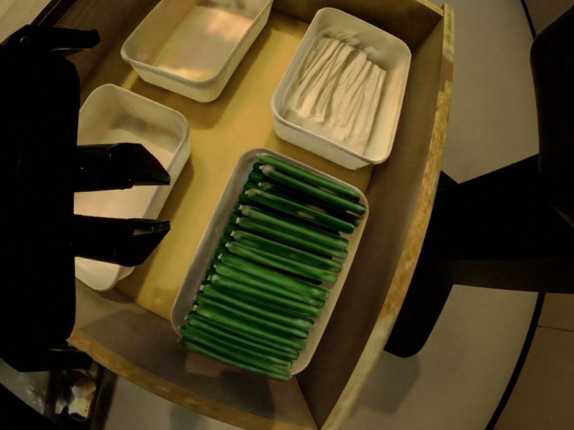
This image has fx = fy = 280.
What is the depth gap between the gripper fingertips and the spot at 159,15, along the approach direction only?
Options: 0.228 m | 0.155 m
0.155 m
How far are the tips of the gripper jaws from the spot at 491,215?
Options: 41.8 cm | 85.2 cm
41.8 cm
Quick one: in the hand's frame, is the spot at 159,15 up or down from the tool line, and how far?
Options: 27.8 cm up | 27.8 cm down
27.8 cm up
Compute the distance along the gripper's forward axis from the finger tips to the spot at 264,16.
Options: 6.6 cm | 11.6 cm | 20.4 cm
20.4 cm
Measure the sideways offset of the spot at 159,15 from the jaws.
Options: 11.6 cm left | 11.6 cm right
11.6 cm left
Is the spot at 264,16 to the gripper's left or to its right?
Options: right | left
right
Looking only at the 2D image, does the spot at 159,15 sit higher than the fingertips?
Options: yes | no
yes
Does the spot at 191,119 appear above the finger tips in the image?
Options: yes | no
yes
